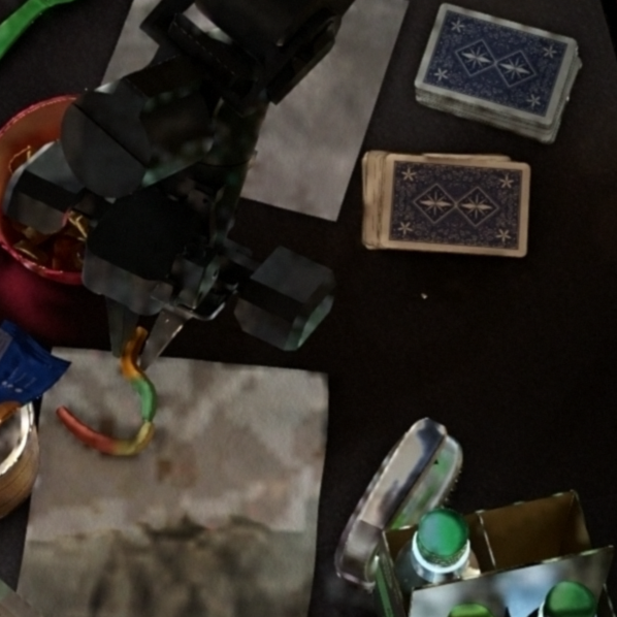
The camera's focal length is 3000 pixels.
How far apart, point to point, are the spot at 488,238 and the gummy worm at 130,361?
A) 0.24m B) 0.15m C) 0.10m D) 0.38m
Answer: A
What's the camera depth reading for the spot at 499,497?
A) 8.12m B) 3.78m C) 1.76m D) 0.82m
Answer: C
The spot at 488,238 — depth?
A) 3.71m B) 0.43m C) 0.89m D) 1.82m
Answer: D
Give me the direct distance from the spot at 42,468 to the spot at 85,25.
A) 0.17m B) 0.30m C) 0.10m D) 0.06m
Answer: B
How far away from the viewer does the gummy worm at 130,361 sit?
A) 0.89m B) 1.72m
Answer: B
what depth is the spot at 378,572 at
A) 0.95m B) 1.68m C) 5.23m D) 2.96m
Answer: B
Distance between the spot at 544,398 and the spot at 499,497 please
A) 0.12m B) 0.07m
Answer: B
What's the distance from my viewpoint to the spot at 42,468?
A) 1.76m B) 1.10m C) 0.69m
Answer: A
